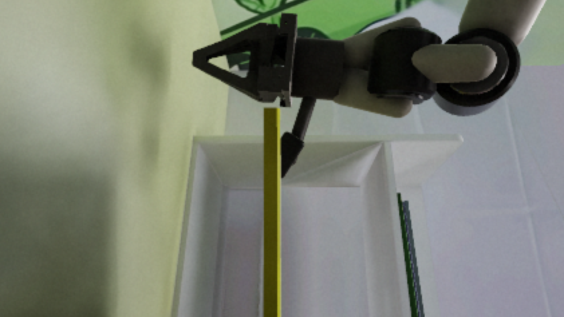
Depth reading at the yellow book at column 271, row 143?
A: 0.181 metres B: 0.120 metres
B: 0.120 metres
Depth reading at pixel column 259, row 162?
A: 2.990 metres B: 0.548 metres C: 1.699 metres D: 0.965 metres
B: 0.548 metres
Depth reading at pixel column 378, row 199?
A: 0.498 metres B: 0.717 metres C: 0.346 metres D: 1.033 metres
A: 0.498 metres
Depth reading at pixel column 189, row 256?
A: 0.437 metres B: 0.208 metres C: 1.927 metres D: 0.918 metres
A: 0.437 metres
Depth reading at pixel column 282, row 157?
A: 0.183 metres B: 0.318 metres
B: 0.318 metres
